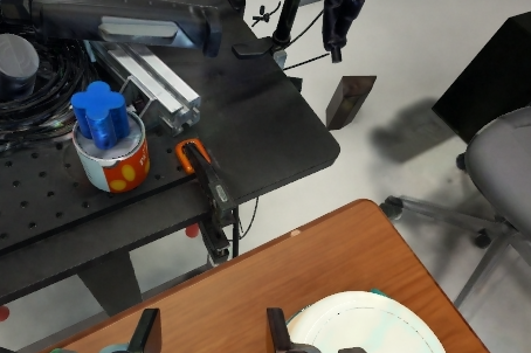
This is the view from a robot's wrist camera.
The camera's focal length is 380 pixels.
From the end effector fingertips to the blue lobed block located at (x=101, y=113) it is 21 centimeters.
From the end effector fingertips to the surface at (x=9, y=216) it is 27 centimeters.
